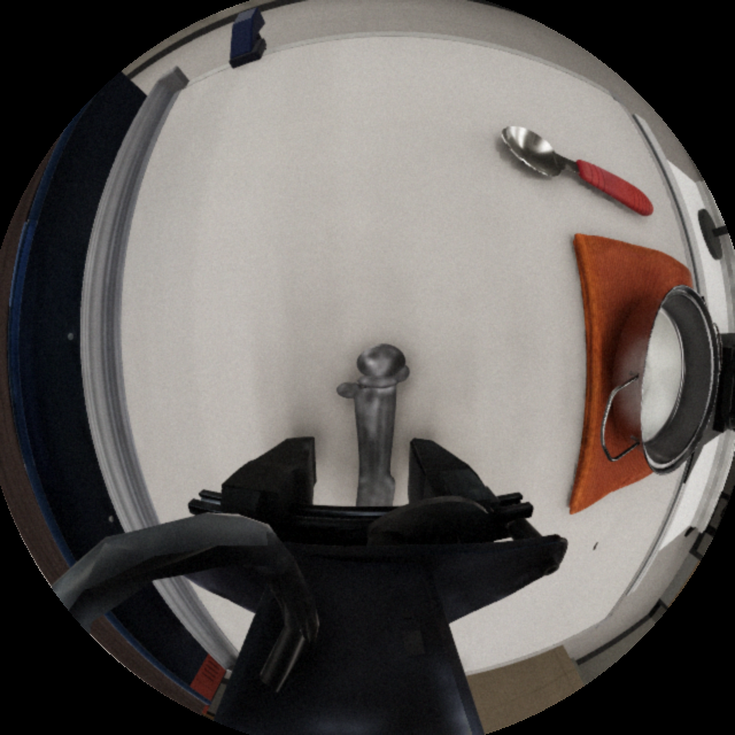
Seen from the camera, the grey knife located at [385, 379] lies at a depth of 106 mm.
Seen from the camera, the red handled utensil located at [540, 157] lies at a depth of 95 mm.
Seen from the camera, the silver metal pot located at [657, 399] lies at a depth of 91 mm.
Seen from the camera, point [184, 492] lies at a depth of 125 mm.
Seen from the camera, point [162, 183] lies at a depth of 111 mm.
